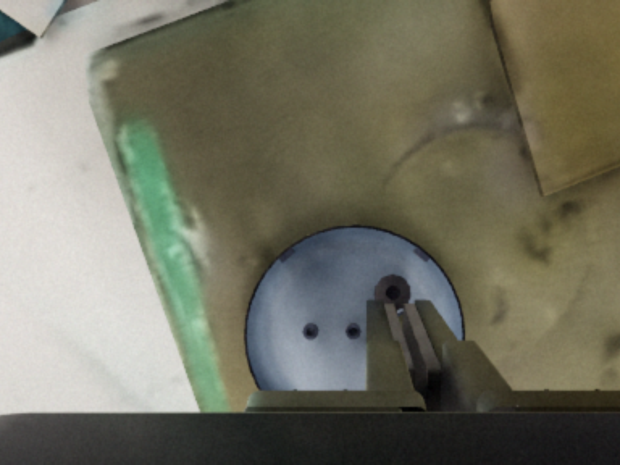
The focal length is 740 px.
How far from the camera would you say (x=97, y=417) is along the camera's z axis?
9.7cm

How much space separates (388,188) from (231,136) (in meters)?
0.051

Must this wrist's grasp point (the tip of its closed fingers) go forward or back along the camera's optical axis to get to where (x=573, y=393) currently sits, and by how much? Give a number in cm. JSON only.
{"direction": "back", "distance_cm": 8.6}

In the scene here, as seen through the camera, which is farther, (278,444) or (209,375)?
(209,375)

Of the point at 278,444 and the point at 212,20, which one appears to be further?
the point at 212,20

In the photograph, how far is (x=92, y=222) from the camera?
0.238m

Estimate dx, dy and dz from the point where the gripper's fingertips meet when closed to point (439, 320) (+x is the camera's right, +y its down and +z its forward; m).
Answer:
(0.008, -0.006, -0.019)

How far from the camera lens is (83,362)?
0.785 feet

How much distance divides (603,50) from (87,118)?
0.162 meters

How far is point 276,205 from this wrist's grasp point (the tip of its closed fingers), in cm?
5.8

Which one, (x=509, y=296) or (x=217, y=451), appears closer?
(x=217, y=451)

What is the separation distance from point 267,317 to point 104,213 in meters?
0.063

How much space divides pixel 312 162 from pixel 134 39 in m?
0.067

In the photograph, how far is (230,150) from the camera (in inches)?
9.06

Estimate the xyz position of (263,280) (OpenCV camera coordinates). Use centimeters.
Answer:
(-1.4, 1.4, 22.2)

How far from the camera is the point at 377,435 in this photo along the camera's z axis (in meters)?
0.091

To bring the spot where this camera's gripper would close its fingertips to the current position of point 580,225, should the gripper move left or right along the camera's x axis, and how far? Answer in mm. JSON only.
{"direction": "right", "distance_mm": 60}

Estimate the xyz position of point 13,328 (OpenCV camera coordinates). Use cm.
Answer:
(-9.5, 3.1, 23.9)

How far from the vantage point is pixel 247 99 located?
230mm

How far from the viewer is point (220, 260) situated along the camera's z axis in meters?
0.231

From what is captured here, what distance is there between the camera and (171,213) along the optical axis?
23.1 centimetres

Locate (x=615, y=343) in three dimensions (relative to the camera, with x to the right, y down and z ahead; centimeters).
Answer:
(9.6, 3.5, 22.8)

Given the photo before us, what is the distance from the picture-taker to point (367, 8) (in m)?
0.228

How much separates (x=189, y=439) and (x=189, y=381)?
14.5 cm

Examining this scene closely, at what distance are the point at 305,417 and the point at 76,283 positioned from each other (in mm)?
160
